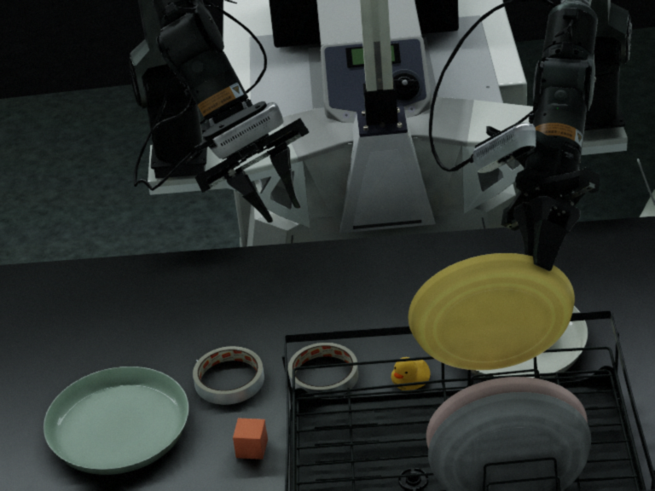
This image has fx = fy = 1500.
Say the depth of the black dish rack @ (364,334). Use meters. approx. 1.83 meters
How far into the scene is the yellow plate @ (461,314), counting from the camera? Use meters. approx. 1.62 meters
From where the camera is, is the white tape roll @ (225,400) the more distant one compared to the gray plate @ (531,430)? yes
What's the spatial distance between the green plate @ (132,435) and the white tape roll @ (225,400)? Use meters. approx. 0.13 meters
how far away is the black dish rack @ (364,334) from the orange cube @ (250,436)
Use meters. approx. 0.19 meters
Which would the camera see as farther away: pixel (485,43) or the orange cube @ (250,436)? pixel (485,43)
